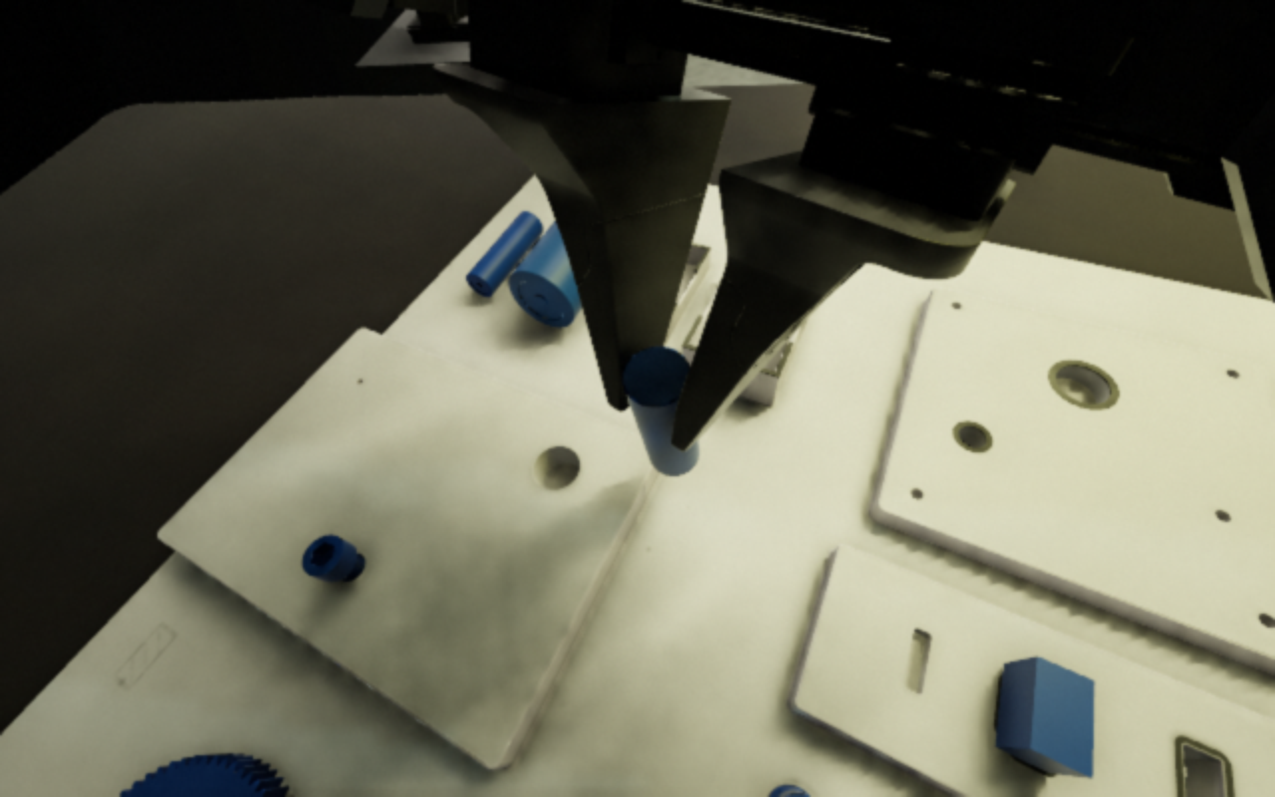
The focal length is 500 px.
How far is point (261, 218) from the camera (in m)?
0.314
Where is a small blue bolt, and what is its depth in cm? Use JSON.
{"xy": [329, 562], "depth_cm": 14.9}
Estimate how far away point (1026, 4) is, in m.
0.056
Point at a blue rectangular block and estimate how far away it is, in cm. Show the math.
Position in the image: (1062, 716)
Endpoints: (1043, 769), (1053, 663)
Size in the image = √((1053 - 1043)² + (769 - 663)²) = 106 px
Actual size ≈ 2.4 cm
Distance = focal length × actual size / size in the image = 500 × 2.4 / 106 = 11.3 cm
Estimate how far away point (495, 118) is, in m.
0.082
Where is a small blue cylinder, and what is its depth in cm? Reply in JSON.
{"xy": [654, 419], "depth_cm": 11.7}
